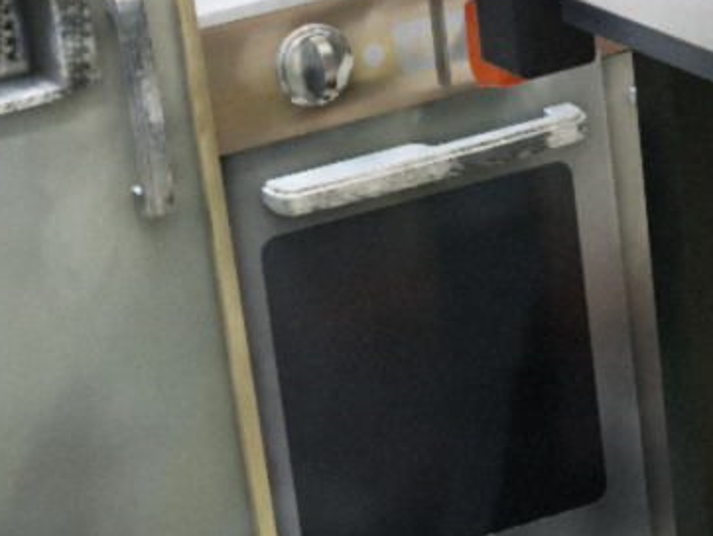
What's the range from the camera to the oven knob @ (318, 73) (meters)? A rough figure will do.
2.2m

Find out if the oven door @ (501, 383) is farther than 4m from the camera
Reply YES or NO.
NO

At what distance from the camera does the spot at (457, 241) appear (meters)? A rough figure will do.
2.3m

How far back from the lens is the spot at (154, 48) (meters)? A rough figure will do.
2.2m

